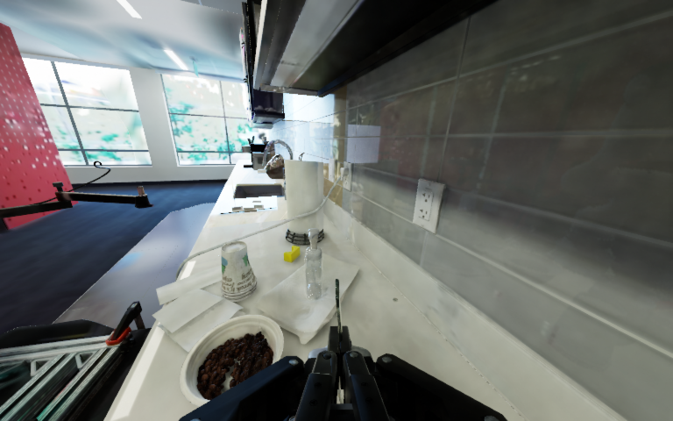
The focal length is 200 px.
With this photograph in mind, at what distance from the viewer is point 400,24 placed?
0.45 meters

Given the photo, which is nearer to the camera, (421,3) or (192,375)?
(192,375)

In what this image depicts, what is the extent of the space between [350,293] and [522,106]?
52.4 cm

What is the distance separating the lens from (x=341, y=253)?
777 millimetres

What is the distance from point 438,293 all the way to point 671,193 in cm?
34.5

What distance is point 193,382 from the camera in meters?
0.32

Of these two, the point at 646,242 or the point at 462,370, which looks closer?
the point at 646,242

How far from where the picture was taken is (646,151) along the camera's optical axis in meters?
0.21

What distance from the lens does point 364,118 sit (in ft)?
2.29

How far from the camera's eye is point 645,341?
21.9 cm

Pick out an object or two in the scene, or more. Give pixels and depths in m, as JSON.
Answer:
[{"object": "white bowl", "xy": [190, 378], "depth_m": 0.315}, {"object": "paper towel roll", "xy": [299, 192], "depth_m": 0.768}]

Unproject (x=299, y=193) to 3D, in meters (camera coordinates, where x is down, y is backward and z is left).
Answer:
(-0.064, -0.769, 0.140)

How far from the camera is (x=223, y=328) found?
1.297 ft

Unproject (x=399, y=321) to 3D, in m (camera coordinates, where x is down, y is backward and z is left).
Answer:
(0.263, -0.486, -0.149)

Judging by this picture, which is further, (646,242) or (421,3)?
(421,3)

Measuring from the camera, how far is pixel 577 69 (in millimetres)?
246

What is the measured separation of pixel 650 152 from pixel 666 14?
0.13m

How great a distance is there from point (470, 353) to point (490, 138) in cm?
40.6
